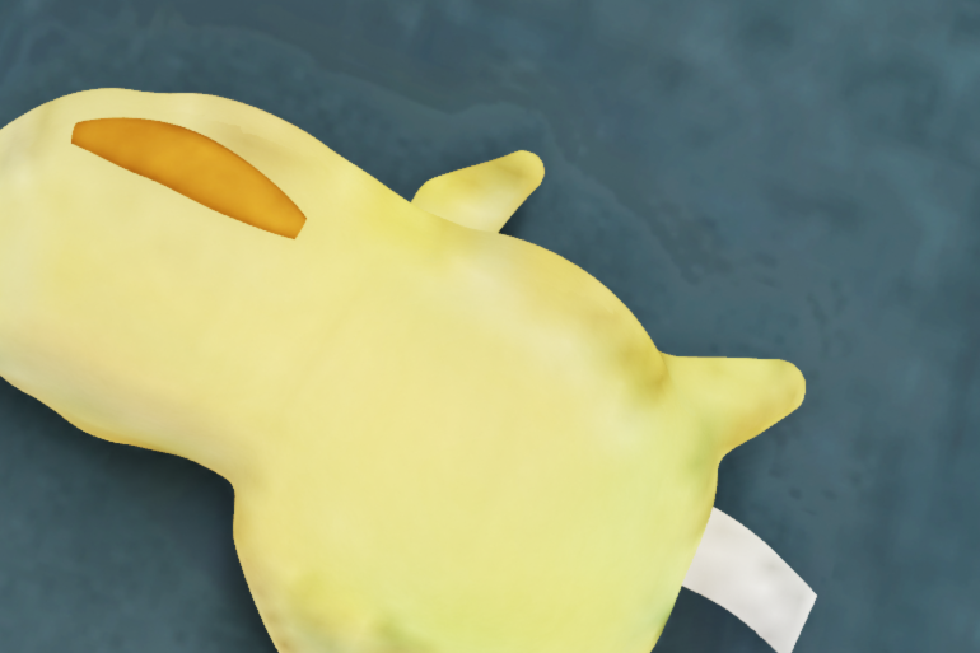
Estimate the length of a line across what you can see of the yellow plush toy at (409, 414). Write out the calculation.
Real size ≈ 19.0 cm
Opposite edges: (34, 109), (665, 622)
Size in pixels = √((665 − 34)² + (622 − 109)²) = 813 px
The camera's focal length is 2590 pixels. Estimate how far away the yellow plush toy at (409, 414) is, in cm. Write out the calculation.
Depth = focal length × real size ÷ size in pixels = 2590 × 19.0 ÷ 813 = 60.5 cm
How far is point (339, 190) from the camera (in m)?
0.61
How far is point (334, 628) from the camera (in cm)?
60.2
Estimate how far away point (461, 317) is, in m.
0.58
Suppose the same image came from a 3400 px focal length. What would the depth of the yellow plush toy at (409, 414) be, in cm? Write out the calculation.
Depth = focal length × real size ÷ size in pixels = 3400 × 19.0 ÷ 813 = 79.5 cm
